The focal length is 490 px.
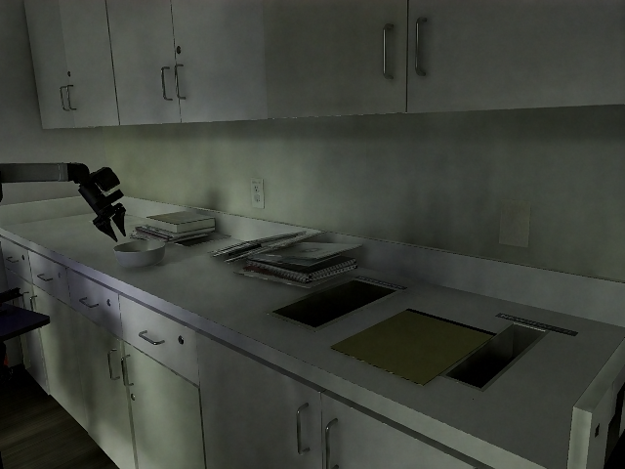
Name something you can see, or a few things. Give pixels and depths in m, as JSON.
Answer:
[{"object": "cabinet door", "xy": [164, 446], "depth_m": 1.495}, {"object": "book", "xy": [187, 220], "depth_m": 2.036}, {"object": "white bowl", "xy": [146, 249], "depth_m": 1.755}]

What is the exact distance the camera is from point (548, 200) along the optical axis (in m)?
1.161

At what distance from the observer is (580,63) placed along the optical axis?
0.780m

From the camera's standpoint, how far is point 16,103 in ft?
8.063

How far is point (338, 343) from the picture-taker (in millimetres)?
1034

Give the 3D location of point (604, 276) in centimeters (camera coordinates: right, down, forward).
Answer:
(66.5, 9.4, 110.5)

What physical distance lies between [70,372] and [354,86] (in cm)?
171.4

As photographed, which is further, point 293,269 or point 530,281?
point 293,269

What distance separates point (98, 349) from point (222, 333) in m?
0.818

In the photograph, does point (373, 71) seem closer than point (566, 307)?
Yes

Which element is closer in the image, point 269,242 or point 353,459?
point 353,459

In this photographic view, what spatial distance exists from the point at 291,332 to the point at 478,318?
0.444 meters

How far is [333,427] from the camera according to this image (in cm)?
93.4

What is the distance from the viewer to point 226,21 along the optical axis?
1.372 meters

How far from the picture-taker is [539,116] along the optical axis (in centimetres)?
114.1

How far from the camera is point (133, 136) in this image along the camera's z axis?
2.543m

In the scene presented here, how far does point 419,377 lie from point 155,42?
54.64 inches

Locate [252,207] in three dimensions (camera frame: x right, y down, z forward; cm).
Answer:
(-24.2, -10.8, 195.4)
